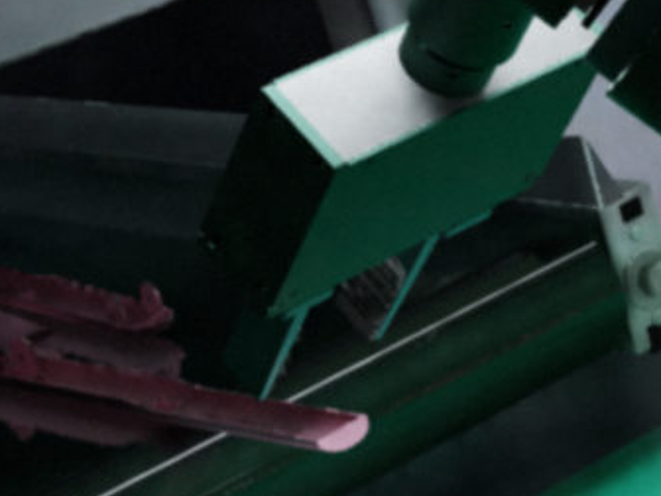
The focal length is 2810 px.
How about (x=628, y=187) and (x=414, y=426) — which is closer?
(x=414, y=426)

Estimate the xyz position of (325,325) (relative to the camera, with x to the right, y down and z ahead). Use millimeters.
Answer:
(-2, 37, 1341)

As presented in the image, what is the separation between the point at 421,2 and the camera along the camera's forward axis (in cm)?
100.5

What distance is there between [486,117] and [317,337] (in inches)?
11.93

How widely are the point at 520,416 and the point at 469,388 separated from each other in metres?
0.145

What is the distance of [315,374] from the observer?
129.3cm

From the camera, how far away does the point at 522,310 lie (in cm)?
135.3

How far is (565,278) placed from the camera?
1371 mm

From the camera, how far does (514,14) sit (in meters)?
0.992

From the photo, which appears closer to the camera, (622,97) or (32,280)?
(622,97)

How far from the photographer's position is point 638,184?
4.607 feet

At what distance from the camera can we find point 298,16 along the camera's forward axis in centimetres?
191.2

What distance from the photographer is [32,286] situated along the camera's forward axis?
1502 millimetres

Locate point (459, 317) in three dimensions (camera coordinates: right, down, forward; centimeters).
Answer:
(6.1, 3.3, 133.7)

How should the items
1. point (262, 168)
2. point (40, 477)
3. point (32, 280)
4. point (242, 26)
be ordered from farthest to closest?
point (242, 26), point (32, 280), point (40, 477), point (262, 168)

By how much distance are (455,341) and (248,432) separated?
16.2 centimetres

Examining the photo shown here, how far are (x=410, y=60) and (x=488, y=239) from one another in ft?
1.291
